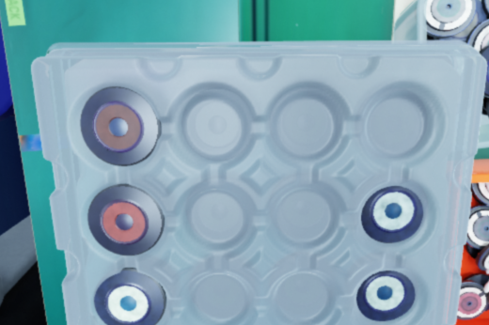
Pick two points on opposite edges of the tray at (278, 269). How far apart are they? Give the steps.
Actual span ≈ 27.8 cm
Edges: (53, 230), (468, 230)
Apparent span = 468 - 53 = 415 px
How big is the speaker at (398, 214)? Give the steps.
Actual span ≈ 4.3 cm
Edges: (361, 214), (423, 214)
Apparent span = 423 - 361 = 62 px
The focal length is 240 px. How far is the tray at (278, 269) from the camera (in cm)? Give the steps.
Distance = focal length * actual span / apparent span = 240 * 27.8 / 415 = 16.1 cm
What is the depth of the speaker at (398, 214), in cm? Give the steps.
Distance = focal length * actual span / apparent span = 240 * 4.3 / 62 = 16.6 cm
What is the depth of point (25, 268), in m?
0.424
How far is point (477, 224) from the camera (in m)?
0.263
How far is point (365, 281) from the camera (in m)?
0.172
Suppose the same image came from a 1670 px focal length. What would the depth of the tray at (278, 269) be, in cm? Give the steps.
Distance = focal length * actual span / apparent span = 1670 * 27.8 / 415 = 111.9 cm
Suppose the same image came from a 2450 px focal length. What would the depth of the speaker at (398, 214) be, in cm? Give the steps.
Distance = focal length * actual span / apparent span = 2450 * 4.3 / 62 = 169.9 cm
